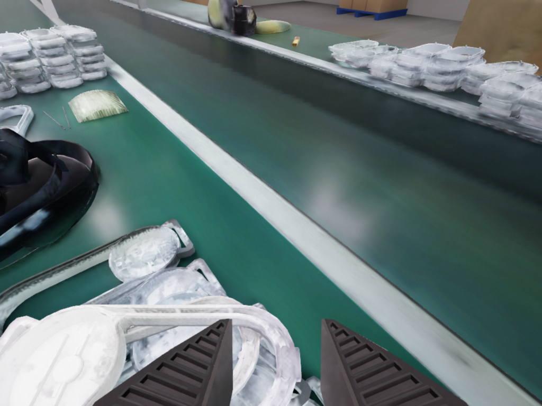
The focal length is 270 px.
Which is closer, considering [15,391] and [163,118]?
[15,391]

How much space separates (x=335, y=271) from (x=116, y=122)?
0.468 metres

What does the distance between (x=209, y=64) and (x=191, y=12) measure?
1013 millimetres

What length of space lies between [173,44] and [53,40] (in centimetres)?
45.2

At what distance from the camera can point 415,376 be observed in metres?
0.070

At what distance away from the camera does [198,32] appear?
110.1 centimetres

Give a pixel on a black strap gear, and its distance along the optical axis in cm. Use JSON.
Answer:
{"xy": [50, 207], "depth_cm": 29.5}

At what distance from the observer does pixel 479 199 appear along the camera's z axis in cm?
33.8

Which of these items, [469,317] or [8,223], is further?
[8,223]

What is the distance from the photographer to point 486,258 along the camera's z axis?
271 mm

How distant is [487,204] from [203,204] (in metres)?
0.347

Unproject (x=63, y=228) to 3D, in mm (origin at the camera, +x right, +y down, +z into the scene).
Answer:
(-223, 27, 292)

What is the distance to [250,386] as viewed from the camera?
6.84 inches

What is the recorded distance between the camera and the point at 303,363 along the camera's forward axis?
20.0 cm

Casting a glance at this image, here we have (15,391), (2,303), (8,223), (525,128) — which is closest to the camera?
(15,391)

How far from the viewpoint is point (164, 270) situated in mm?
241

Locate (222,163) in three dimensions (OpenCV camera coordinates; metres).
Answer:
(-0.071, -0.057, 0.394)

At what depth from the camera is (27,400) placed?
0.471 ft
